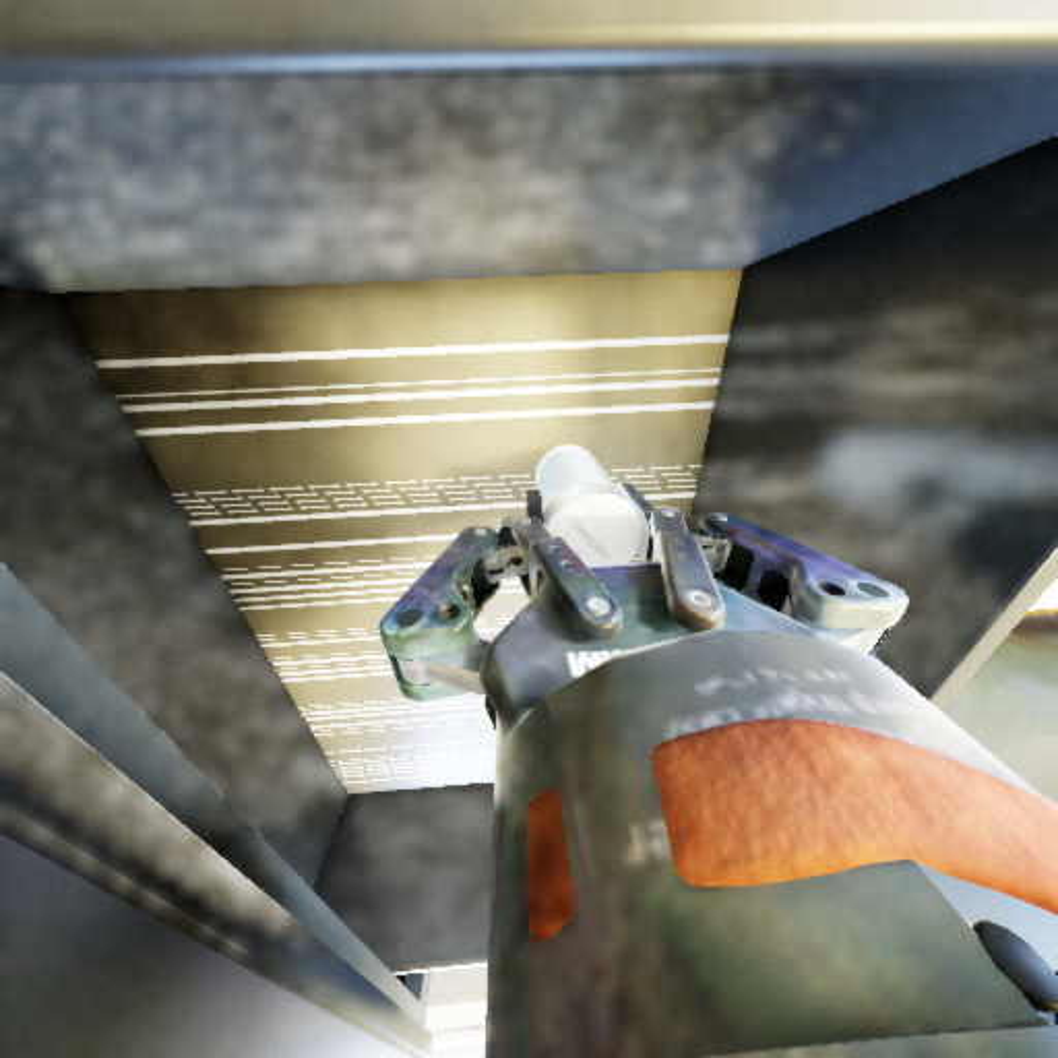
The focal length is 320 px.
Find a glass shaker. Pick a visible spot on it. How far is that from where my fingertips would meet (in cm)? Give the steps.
Where the fingertips would meet: pixel (580, 500), depth: about 17.6 cm
Glass shaker: pixel (571, 472), depth: about 15.9 cm
Forward = object depth - fingertip depth = 15.9 - 17.6 = -1.7 cm
Right of the fingertips: about -0.6 cm
Down from the fingertips: about -1.3 cm
Straight-line distance = sqrt(forward^2 + right^2 + down^2) = sqrt((-1.7)^2 + (-0.6)^2 + (-1.3)^2) = 2.2 cm
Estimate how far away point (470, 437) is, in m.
0.215
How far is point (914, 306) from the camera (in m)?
0.106
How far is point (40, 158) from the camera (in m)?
0.069
